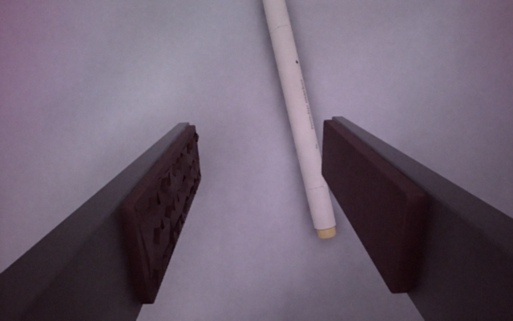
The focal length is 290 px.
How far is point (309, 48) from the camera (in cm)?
16.8
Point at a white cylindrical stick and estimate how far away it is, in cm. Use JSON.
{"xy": [289, 59], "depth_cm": 15.6}
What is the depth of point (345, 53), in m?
0.167
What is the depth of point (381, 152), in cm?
6.1
